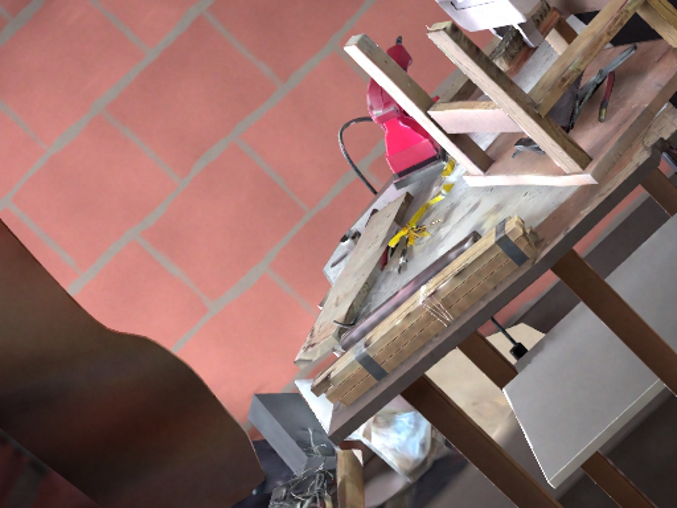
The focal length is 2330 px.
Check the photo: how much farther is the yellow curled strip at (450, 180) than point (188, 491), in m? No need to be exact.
1.3 m.
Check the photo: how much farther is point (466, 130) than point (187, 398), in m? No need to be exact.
1.1 m.
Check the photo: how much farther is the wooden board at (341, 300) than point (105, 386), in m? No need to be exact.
1.3 m.
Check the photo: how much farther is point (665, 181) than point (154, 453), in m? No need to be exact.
1.5 m.
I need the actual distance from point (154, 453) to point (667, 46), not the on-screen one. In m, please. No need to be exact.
Estimated: 1.2 m.
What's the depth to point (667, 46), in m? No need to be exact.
Maybe 2.9 m.
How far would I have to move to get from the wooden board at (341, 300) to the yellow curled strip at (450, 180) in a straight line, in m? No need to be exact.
Around 0.2 m, point to point.
